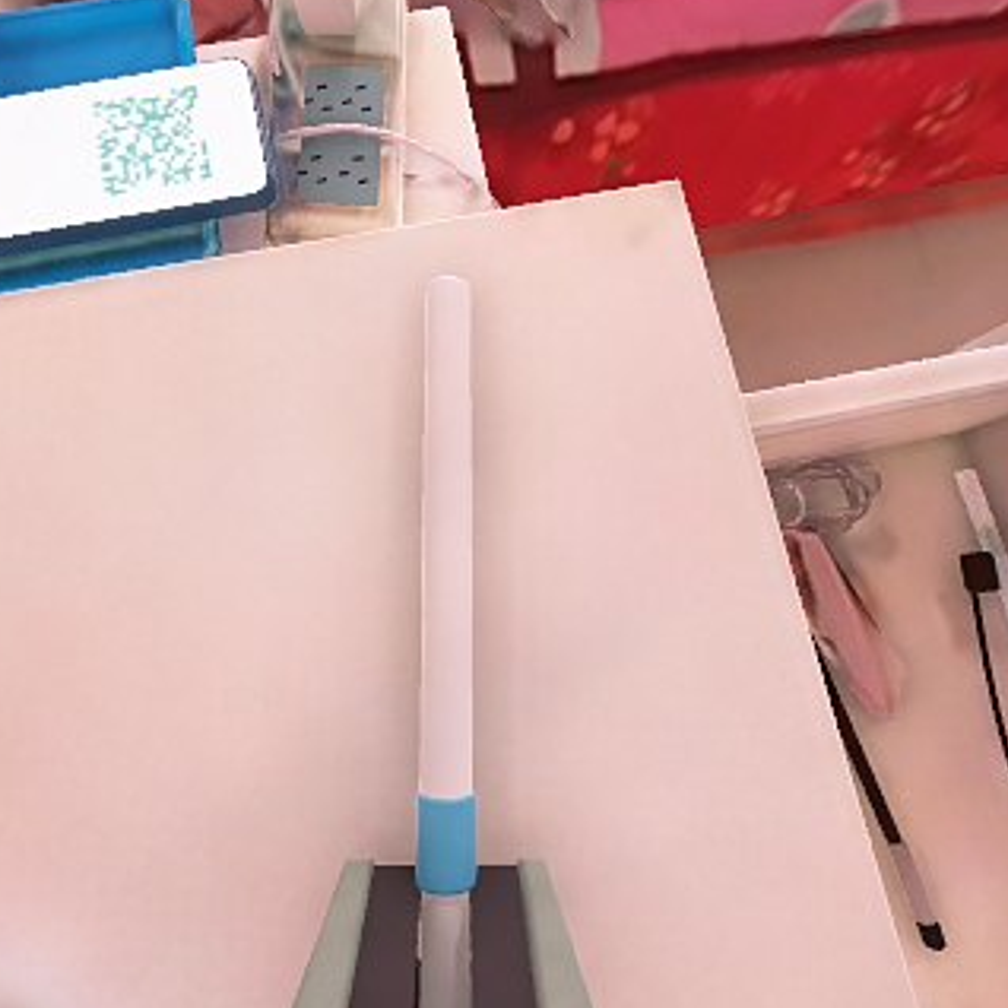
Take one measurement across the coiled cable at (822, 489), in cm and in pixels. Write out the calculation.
Actual size ~ 3.4 cm
Opposite edges: (822, 457), (822, 532)
Size in the image = 532 - 457 = 75 px
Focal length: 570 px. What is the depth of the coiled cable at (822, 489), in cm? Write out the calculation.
Distance from the camera = focal length * actual size / size in the image = 570 * 3.4 / 75 = 25.8 cm
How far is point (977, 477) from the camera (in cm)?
26.5
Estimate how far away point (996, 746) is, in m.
0.25
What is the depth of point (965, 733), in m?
0.25
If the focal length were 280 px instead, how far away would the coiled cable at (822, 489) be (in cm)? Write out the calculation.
Distance from the camera = focal length * actual size / size in the image = 280 * 3.4 / 75 = 12.7 cm
